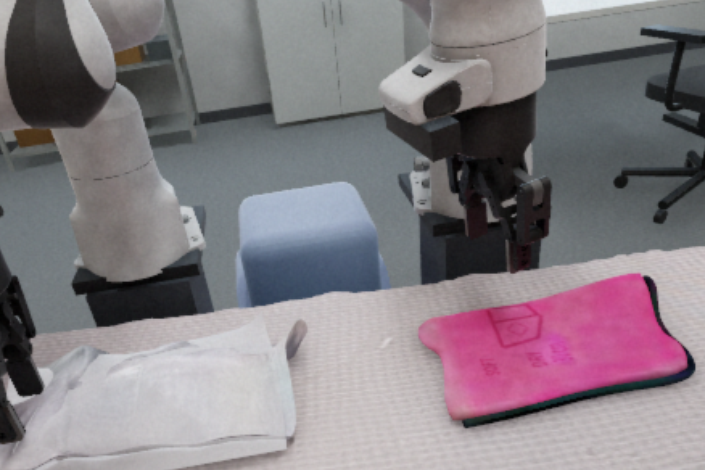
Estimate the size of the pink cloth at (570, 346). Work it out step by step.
True span ≈ 23.0 cm
Opposite edges: (444, 375), (664, 325)
Span in pixels = √((664 − 444)² + (375 − 325)²) = 226 px
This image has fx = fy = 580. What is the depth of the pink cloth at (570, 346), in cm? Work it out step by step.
Distance = focal length × true span ÷ span in pixels = 580 × 23.0 ÷ 226 = 59.0 cm
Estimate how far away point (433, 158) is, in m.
0.448
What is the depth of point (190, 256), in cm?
80.7
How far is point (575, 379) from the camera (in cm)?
52.7
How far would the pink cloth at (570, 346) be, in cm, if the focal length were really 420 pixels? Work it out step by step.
Distance = focal length × true span ÷ span in pixels = 420 × 23.0 ÷ 226 = 42.7 cm
